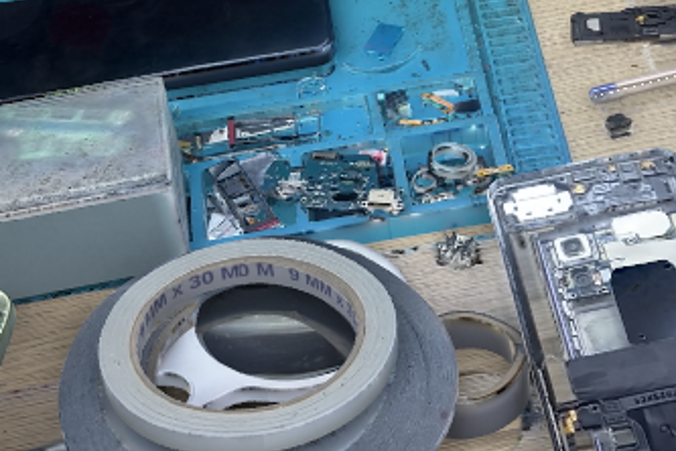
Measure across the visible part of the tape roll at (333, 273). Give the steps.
Real size ≈ 10.4 cm
Edges: (99, 346), (397, 346)
Size in pixels = 397 − 99 = 298 px
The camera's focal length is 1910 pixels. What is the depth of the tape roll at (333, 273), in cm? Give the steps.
Distance = focal length × real size / size in pixels = 1910 × 10.4 / 298 = 66.7 cm
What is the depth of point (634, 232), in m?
0.717
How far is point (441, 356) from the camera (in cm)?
67.3
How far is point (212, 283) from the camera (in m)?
0.703
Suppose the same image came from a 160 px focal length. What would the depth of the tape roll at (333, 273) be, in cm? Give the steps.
Distance = focal length × real size / size in pixels = 160 × 10.4 / 298 = 5.6 cm
